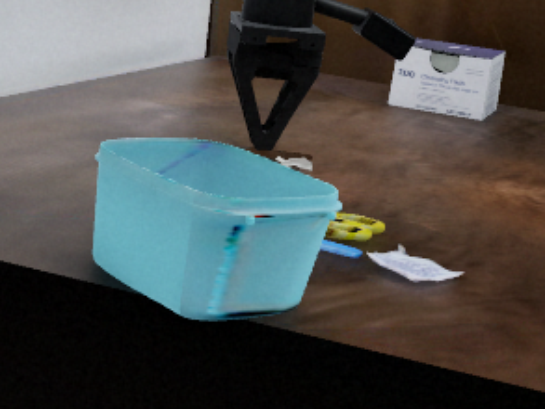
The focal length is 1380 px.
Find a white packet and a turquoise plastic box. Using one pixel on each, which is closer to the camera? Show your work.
White packet: pixel (404, 266), depth ≈ 82.0 cm
Turquoise plastic box: pixel (255, 233), depth ≈ 68.4 cm
Compare the depths: 68.4 < 82.0
Closer to the camera: turquoise plastic box
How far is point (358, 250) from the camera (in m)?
0.854
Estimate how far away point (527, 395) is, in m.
0.656
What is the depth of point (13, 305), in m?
0.805
